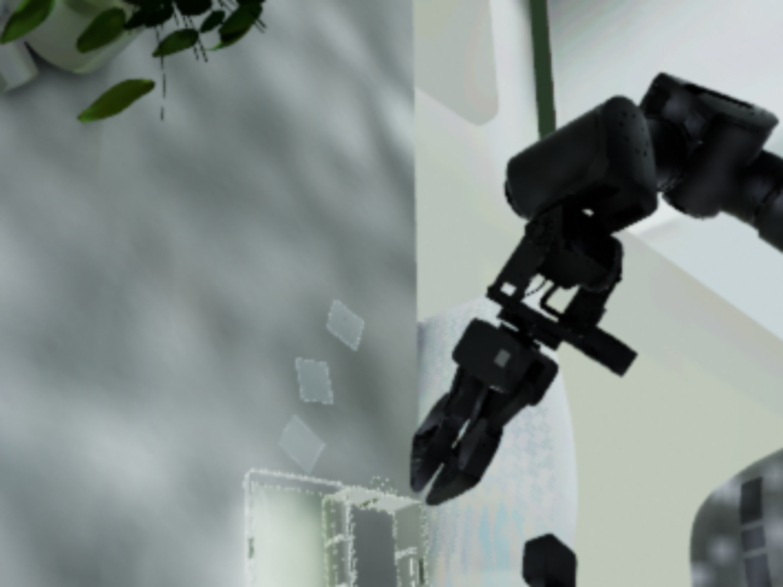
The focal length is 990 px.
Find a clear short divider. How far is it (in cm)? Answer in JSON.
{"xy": [307, 380], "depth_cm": 114.0}
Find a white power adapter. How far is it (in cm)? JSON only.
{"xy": [5, 62], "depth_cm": 98.2}
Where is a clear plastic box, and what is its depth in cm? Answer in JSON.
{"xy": [373, 566], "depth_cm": 111.4}
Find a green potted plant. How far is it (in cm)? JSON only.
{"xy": [62, 34], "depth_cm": 99.8}
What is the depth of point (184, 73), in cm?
117.2
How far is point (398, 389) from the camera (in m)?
1.244
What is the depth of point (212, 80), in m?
1.201
